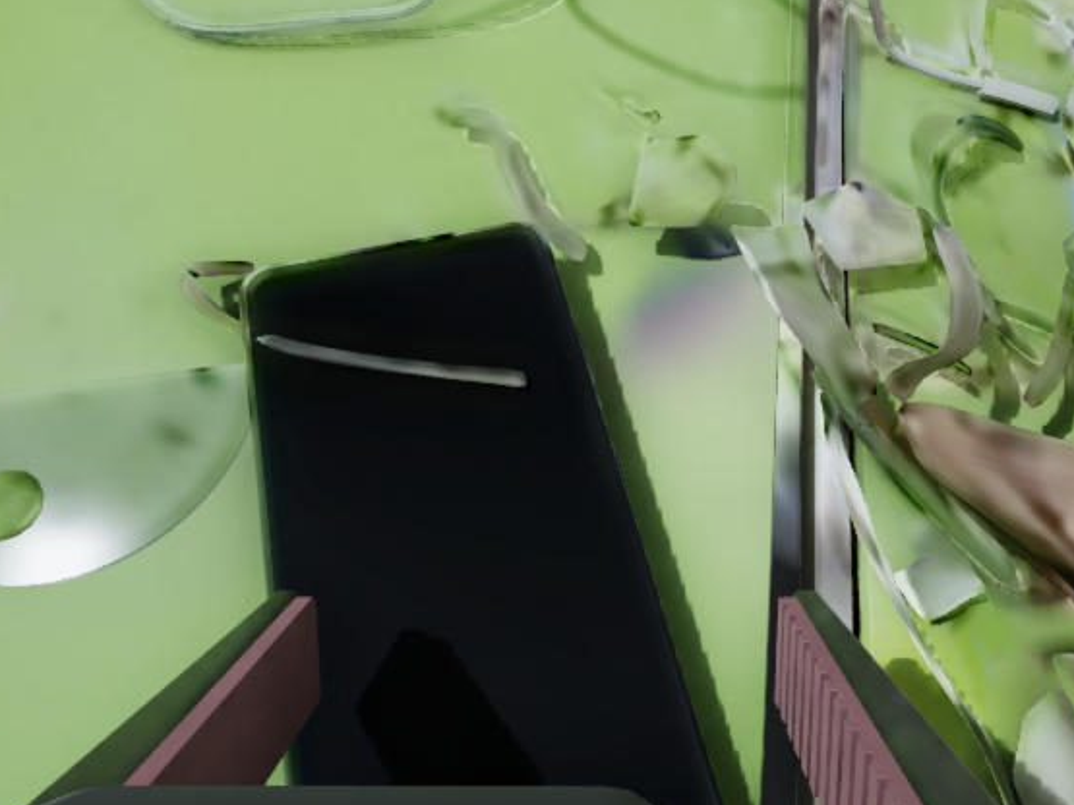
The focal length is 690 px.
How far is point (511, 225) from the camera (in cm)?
18.7
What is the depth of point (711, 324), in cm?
19.6
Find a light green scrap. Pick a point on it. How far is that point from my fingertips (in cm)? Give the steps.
Where the fingertips would meet: pixel (552, 610), depth ~ 13.5 cm
Light green scrap: pixel (695, 163), depth ~ 19.1 cm
Forward = object depth - fingertip depth = 19.1 - 13.5 = 5.6 cm
Right of the fingertips ~ 3.6 cm
Down from the fingertips ~ -10.3 cm
Distance = sqrt(forward**2 + right**2 + down**2) = sqrt(5.6**2 + 3.6**2 + (-10.3)**2) = 12.3 cm
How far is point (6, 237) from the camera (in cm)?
19.6
